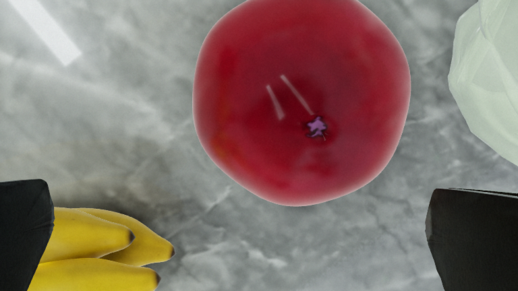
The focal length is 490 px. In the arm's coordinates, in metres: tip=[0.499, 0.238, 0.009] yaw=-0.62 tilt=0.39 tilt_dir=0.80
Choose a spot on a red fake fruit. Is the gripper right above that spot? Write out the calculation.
Red fake fruit: at (324, 104)
Spot straight below the gripper: (233, 128)
Error right in the image: about 0.025 m
Error up in the image: about 0.008 m
Image right, in the arm's axes = (cos(yaw), sin(yaw)) = (cos(-0.62), sin(-0.62)) = (0.814, -0.581)
Image up, in the arm's axes = (-sin(yaw), cos(yaw)) = (0.581, 0.814)
Move = error right * image right + error up * image up = 0.025 * (0.814, -0.581) + 0.008 * (0.581, 0.814) = (0.025, -0.008) m
Target = tip + move = (0.499, 0.238) + (0.025, -0.008) = (0.524, 0.230) m
Distance to move = sqrt(0.025^2 + (-0.008)^2) = 0.026 m
Lined up (within 0.02 m)? 0.026 >= 0.02, so no
